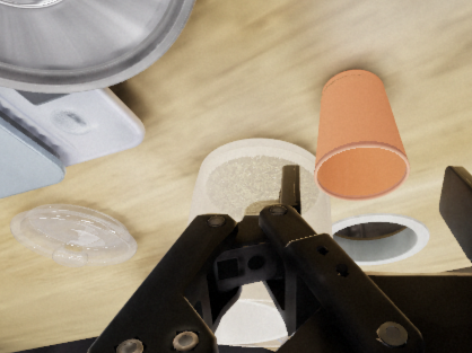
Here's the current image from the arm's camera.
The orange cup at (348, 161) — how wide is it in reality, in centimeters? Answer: That'd be about 3.4 cm.
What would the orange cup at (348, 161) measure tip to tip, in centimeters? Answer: I'd guess 6.1 cm.
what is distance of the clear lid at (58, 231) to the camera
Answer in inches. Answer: 11.7 in, roughly.
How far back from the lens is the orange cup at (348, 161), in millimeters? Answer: The camera is 196 mm from the orange cup at (348, 161).
